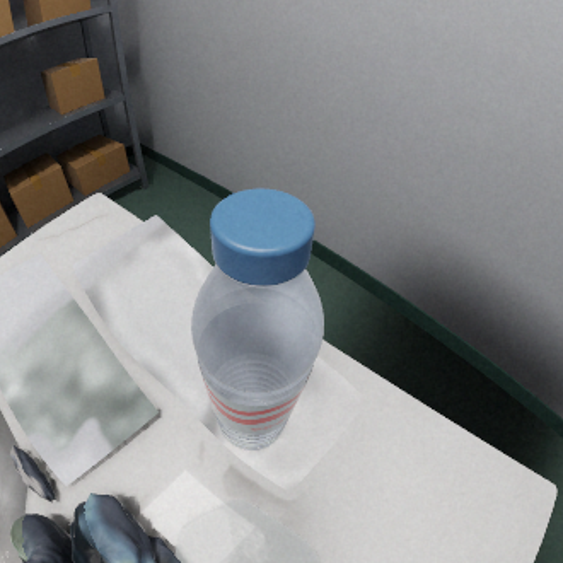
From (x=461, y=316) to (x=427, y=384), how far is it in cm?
28.7

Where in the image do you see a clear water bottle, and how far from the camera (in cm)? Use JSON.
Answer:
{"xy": [255, 379], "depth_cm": 10.8}

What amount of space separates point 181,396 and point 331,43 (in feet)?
3.422

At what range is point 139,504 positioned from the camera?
193 millimetres

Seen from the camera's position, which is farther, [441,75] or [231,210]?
[441,75]

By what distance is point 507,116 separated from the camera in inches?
23.58

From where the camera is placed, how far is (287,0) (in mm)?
751

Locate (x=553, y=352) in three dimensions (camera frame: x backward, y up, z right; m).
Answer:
(-0.822, -0.261, 1.005)

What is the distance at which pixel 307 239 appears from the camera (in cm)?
8.2

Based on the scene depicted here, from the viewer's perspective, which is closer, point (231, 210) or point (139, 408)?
point (231, 210)

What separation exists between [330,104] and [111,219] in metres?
0.855

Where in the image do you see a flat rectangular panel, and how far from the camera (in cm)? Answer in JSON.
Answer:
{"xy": [31, 340], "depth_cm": 26.5}

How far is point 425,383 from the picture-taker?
107.2 centimetres

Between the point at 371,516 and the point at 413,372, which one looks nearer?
the point at 371,516

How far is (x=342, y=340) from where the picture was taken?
1.172m

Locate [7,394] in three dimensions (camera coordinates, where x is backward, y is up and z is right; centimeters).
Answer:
(-21.7, -12.3, -27.7)

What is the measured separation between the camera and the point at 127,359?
279 millimetres

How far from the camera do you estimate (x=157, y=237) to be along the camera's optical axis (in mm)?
373

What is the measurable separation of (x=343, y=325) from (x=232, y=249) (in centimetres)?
118.3
